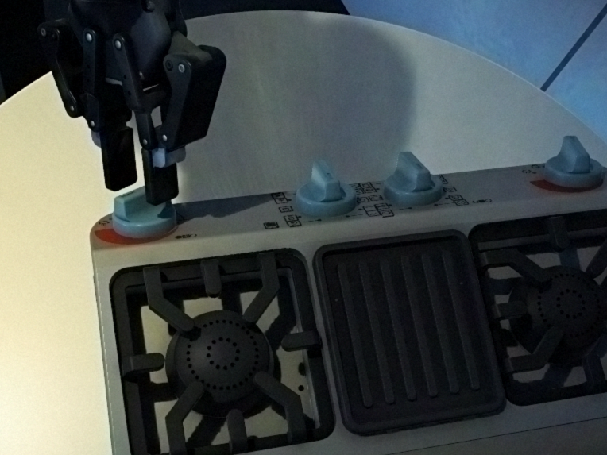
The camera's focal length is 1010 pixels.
how far apart the point at x=265, y=437 and the grey toy stove at x=253, y=347
Measure in centimetres.
Answer:
5.6
Estimate how far from the lens the point at x=489, y=228 is. Measure in centimetres.
Answer:
67.4
Given 200 centimeters, is the point at x=342, y=100 nearer the camera than that?
Answer:
yep
How far does the camera sit from the grey toy stove at x=253, y=347? Measure in centimetres.
Answer:
61.9
Which of these two is further from the camera: the point at x=408, y=314, the point at x=501, y=108?
Answer:
point at x=501, y=108
I need to know: is the point at x=240, y=220 nearer the camera than the point at x=254, y=36 is?
Answer:
yep
How far back from the lens is the point at x=265, y=437? Measure in centimetres.
Answer:
60.2
